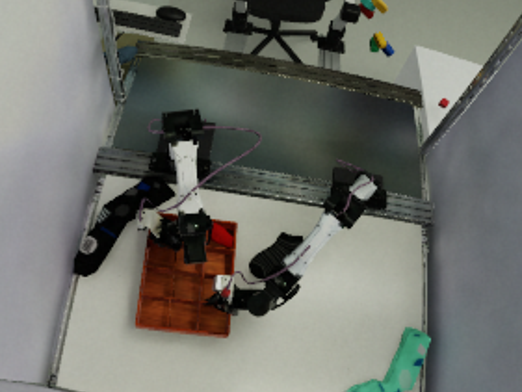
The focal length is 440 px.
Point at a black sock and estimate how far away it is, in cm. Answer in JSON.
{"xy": [93, 240], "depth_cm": 131.9}
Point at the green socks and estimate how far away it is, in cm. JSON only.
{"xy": [415, 346], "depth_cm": 126.4}
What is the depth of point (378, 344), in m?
1.275
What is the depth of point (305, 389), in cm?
121.0
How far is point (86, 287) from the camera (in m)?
1.276
